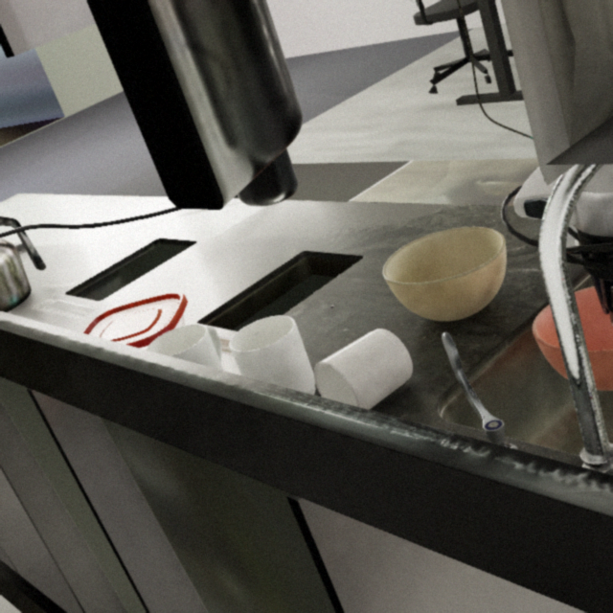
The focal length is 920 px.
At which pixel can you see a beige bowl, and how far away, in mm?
(429, 263), 1164 mm

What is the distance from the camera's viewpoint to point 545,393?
1071mm

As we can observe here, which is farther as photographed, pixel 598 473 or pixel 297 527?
pixel 297 527

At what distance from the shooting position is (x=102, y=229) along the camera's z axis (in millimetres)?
2016

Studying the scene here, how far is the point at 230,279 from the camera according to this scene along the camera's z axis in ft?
4.841

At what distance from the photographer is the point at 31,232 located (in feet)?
7.249

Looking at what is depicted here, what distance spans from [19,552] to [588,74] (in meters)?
2.114

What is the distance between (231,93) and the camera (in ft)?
2.395

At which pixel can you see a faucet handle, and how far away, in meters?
(489, 421), 0.774 meters

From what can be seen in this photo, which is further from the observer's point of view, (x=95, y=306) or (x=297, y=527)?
(x=95, y=306)

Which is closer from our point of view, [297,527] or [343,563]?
[343,563]

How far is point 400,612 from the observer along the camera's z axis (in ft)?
3.358

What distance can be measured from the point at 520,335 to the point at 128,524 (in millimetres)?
784

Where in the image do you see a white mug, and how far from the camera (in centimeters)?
(365,366), 94.8 centimeters

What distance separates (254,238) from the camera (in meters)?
1.621

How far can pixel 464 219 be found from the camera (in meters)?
1.376

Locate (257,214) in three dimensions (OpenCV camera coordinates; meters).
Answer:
(-0.094, -0.176, 1.743)

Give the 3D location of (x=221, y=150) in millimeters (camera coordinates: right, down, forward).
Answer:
(-68, -124, 730)

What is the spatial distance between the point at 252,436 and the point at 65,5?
0.449m

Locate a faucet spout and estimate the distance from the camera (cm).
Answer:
(555, 209), 60.7 cm

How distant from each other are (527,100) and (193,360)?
0.644 meters
